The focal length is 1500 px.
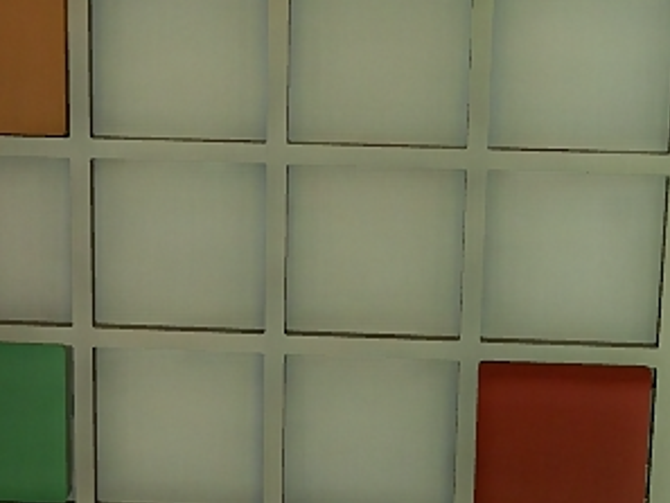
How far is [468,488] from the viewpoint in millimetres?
229

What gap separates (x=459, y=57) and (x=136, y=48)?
0.047 metres

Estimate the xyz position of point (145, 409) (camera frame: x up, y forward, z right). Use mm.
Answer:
(-24, 232, -29)

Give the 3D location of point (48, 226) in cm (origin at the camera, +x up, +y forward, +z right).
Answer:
(0.4, 22.6, -4.3)

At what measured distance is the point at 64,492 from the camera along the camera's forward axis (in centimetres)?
23.2

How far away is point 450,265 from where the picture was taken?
224 mm

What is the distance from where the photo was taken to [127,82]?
0.220 m

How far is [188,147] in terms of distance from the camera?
0.219 meters

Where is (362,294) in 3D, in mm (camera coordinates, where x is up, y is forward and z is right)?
(-6, 226, 4)

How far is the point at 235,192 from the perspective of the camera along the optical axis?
22.3 cm

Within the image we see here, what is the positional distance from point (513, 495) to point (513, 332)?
0.080 feet

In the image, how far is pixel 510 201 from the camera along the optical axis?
0.724 feet

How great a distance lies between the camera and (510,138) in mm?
218

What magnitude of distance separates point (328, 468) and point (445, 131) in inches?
2.18

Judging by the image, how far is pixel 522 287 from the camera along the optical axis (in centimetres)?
22.4
